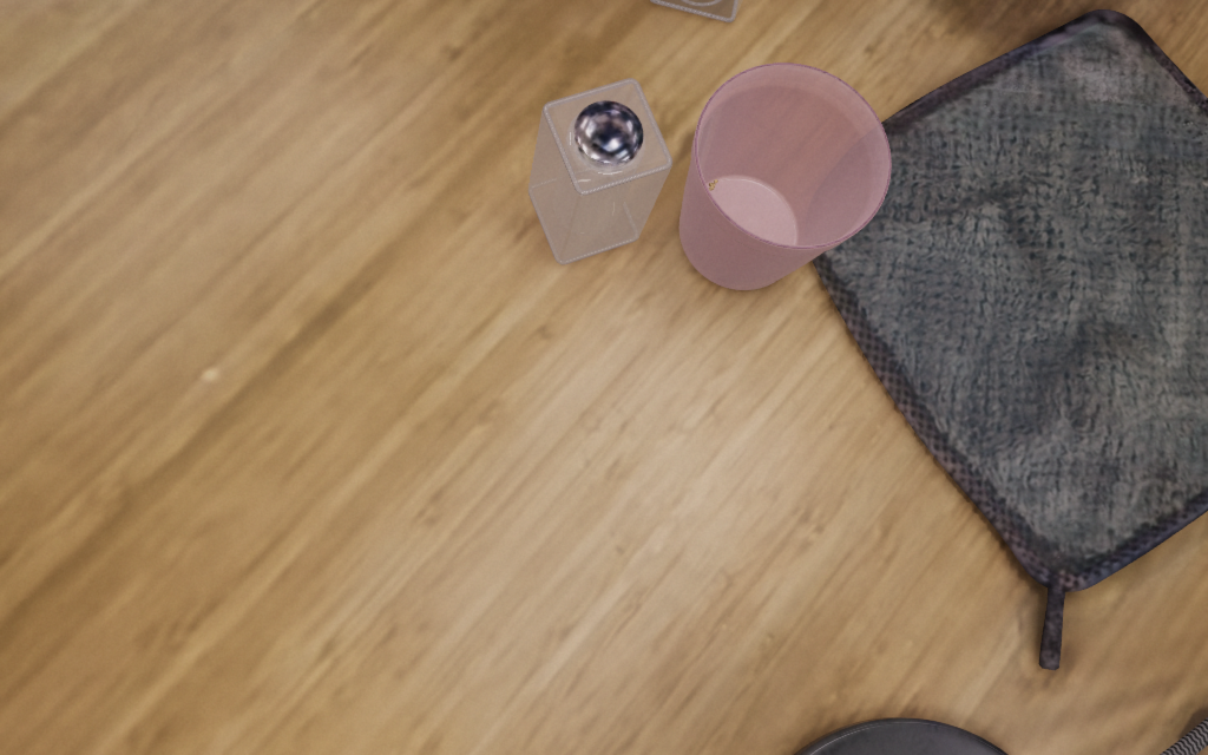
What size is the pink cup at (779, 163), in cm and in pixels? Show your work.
Physical size ≈ 8.8 cm
Opposite edges: (679, 223), (872, 109)
Size in the image = sqrt((872 - 679)^2 + (223 - 109)^2) = 224 px
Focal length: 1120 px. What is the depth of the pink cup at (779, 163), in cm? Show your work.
Depth = focal length * physical size / size in the image = 1120 * 8.8 / 224 = 44.0 cm
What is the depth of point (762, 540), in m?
0.463
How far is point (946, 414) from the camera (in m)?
0.482
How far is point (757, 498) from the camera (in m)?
0.467
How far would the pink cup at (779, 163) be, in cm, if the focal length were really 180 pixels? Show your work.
Depth = focal length * physical size / size in the image = 180 * 8.8 / 224 = 7.1 cm
